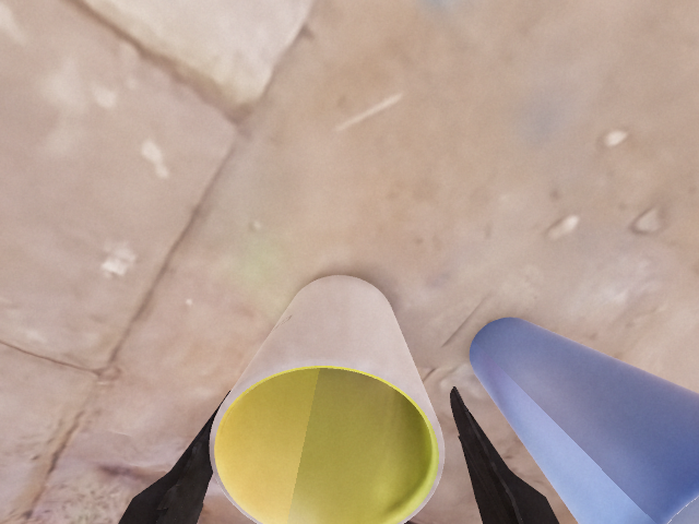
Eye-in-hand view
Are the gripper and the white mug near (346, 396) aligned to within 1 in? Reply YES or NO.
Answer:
NO
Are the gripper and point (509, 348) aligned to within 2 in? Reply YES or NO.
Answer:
NO
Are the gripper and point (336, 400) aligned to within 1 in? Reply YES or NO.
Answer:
NO
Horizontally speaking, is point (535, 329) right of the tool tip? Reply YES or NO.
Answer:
YES
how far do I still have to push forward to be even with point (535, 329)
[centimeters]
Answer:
3.7 cm
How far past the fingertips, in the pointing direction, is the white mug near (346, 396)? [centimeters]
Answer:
1.6 cm
